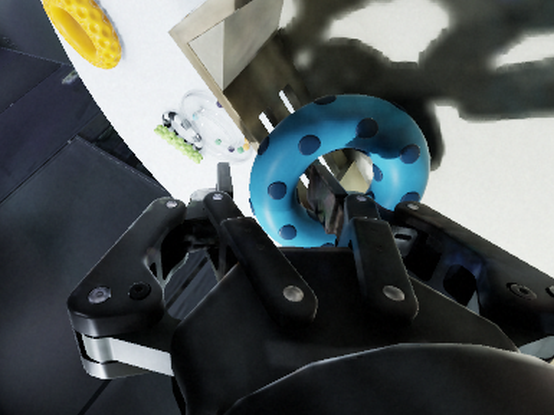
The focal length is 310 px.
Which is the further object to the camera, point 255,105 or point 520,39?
point 255,105

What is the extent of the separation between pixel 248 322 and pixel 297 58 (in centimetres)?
15.3

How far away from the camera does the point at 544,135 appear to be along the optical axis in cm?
15.0

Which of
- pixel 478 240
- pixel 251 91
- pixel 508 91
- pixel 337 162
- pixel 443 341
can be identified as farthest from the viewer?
pixel 337 162

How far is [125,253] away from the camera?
0.09 metres

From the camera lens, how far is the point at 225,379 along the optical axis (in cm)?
6.4

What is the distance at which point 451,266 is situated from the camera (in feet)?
0.40

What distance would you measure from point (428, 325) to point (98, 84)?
46.5 centimetres

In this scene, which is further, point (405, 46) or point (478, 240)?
point (405, 46)

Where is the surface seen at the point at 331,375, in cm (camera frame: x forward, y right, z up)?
(4.6, 0.6, -2.3)

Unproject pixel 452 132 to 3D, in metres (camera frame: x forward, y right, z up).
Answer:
(0.170, 0.081, 0.038)

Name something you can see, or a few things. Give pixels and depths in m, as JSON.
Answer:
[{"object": "dimpled ring", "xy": [71, 7], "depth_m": 0.222}]

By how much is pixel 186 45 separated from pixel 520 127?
0.491 feet

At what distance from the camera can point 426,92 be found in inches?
6.23

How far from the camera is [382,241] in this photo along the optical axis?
104 mm

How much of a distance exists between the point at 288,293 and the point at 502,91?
0.13 meters

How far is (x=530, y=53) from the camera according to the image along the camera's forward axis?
0.417 ft

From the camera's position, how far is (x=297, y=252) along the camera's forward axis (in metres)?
0.10
